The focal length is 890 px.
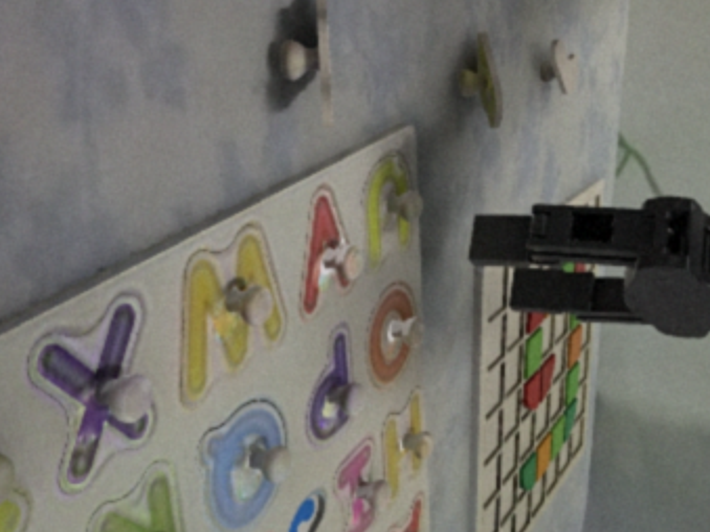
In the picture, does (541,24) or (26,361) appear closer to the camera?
(26,361)

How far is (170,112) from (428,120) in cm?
16.5

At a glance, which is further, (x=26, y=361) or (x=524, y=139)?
(x=524, y=139)

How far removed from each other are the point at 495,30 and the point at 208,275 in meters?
0.242

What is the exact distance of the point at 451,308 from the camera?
440 mm

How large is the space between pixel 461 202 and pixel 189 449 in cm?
21.4

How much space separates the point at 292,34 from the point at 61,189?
0.347 feet

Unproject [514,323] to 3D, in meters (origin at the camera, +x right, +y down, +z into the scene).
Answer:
(0.093, 0.034, 0.518)

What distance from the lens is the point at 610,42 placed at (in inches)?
24.44

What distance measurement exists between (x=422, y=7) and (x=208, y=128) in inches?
5.66

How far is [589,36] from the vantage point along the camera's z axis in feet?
1.888

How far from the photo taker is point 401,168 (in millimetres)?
356

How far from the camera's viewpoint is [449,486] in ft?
1.553

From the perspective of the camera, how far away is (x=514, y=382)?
0.534 metres

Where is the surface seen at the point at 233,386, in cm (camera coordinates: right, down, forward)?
(-3.8, 3.8, 27.9)

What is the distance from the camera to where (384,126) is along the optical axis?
1.158 ft

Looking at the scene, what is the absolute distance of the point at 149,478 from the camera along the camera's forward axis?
25.1 centimetres

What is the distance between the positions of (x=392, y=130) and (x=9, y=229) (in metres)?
0.180

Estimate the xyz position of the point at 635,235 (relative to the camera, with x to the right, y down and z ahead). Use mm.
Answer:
(92, -10, 289)

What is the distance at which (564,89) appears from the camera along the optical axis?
49.6cm
